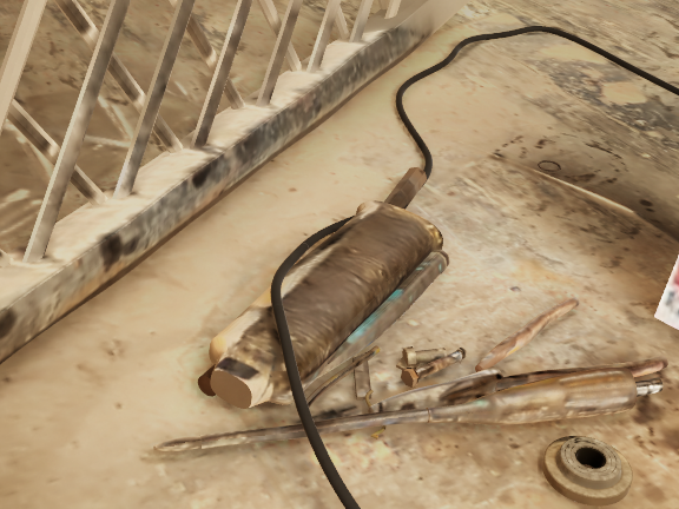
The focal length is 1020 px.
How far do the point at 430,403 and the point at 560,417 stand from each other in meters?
0.091

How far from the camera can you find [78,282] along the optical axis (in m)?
0.650

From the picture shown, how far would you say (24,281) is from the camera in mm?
626

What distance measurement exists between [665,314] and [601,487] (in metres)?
0.225

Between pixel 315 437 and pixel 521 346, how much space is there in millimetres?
224

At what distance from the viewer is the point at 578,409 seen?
0.712 metres

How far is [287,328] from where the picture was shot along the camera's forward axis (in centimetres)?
69.9

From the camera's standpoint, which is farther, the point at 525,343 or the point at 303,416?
the point at 525,343

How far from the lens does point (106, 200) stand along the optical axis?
735 millimetres

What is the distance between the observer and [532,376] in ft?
2.451

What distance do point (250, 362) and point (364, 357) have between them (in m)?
0.101

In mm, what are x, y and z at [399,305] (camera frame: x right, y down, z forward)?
(46, 40, 795)

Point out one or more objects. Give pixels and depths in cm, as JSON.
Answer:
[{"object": "black cable", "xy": [317, 442], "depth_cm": 62.9}, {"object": "round metal flange", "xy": [605, 469], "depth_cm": 66.6}]

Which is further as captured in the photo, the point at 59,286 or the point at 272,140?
the point at 272,140

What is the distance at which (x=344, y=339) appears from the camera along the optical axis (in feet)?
2.459

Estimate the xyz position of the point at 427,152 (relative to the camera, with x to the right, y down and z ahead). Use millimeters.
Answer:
(90, -104, 1045)

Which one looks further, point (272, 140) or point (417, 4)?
point (417, 4)

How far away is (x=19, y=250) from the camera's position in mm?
676
